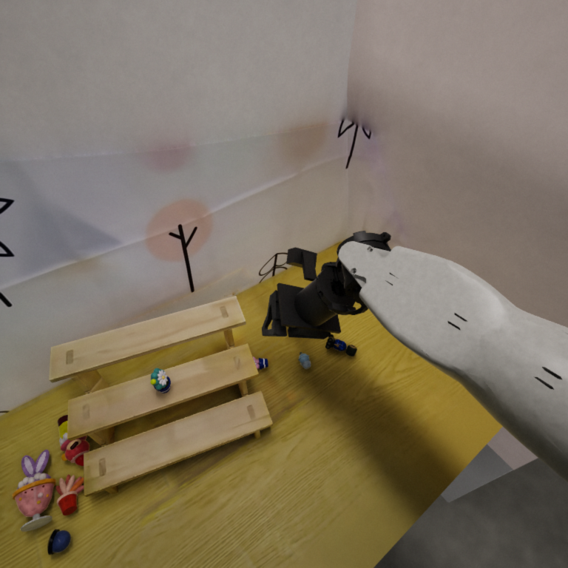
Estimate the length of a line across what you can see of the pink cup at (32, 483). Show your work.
True span: about 10.9 cm
Opposite edges: (26, 454), (42, 525)
Span in pixels = sqrt((42 - 26)^2 + (525 - 454)^2) = 73 px
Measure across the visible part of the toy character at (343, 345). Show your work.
True span: about 6.1 cm
Opposite edges: (327, 340), (356, 350)
Span in pixels = sqrt((356 - 327)^2 + (350 - 340)^2) = 31 px
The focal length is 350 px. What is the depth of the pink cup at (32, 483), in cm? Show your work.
Depth = focal length * true span / span in pixels = 350 * 10.9 / 73 = 52.3 cm
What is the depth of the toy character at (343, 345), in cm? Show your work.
Depth = focal length * true span / span in pixels = 350 * 6.1 / 31 = 68.9 cm
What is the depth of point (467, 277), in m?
0.313
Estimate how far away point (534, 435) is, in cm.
25.8
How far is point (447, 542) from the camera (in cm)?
111.3
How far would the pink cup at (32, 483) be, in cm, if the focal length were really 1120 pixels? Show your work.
Depth = focal length * true span / span in pixels = 1120 * 10.9 / 73 = 167.2 cm
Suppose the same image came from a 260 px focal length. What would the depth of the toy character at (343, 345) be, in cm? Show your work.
Depth = focal length * true span / span in pixels = 260 * 6.1 / 31 = 51.2 cm
